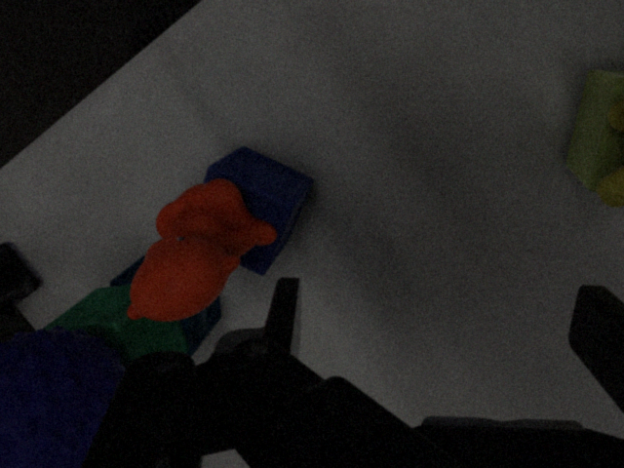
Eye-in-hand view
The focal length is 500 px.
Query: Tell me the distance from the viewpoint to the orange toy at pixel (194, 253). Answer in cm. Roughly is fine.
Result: 24 cm
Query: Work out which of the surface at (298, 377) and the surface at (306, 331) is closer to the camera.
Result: The surface at (298, 377)
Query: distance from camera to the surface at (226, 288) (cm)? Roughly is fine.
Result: 38 cm
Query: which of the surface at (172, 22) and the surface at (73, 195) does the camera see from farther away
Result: The surface at (172, 22)
